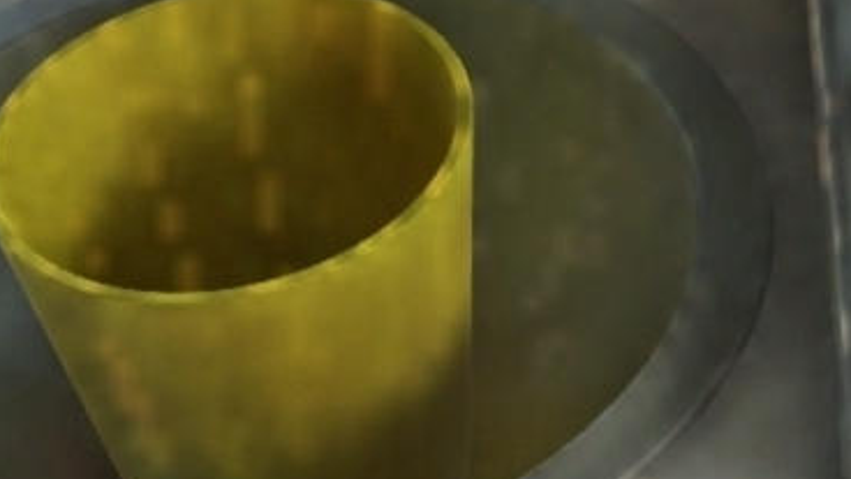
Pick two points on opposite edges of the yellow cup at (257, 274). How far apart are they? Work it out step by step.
Physical size ≈ 6.7 cm
Endpoints: (39, 319), (471, 232)
Size in pixels = √((471 - 39)² + (319 - 232)²) = 441 px
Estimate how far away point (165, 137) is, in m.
0.46
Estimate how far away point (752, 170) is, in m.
0.43
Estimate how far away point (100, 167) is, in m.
0.45
